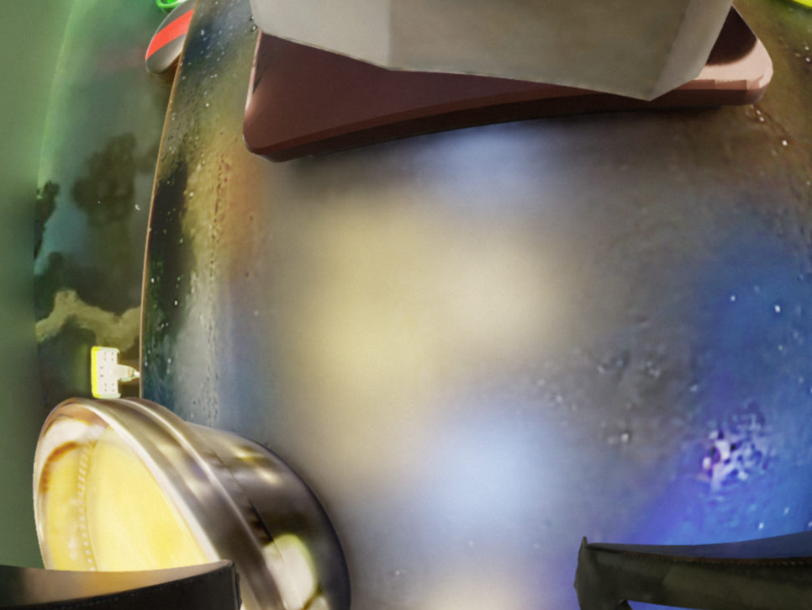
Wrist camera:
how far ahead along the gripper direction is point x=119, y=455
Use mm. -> Still 211 mm.
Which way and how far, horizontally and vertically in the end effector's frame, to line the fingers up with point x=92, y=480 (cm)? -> Move the gripper 27 cm to the left and 8 cm down.
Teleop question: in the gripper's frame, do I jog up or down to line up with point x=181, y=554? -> To aim directly at point x=181, y=554, the end effector must shift, in its own frame, down.
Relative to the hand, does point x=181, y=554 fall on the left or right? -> Point x=181, y=554? left.
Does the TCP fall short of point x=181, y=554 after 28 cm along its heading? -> no
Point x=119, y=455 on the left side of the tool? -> yes
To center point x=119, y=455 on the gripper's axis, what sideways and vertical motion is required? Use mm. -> Aligning the claw with point x=119, y=455 in the gripper frame takes 216 mm to the left and 40 mm down.
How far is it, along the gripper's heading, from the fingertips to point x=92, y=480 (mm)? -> Still 238 mm.
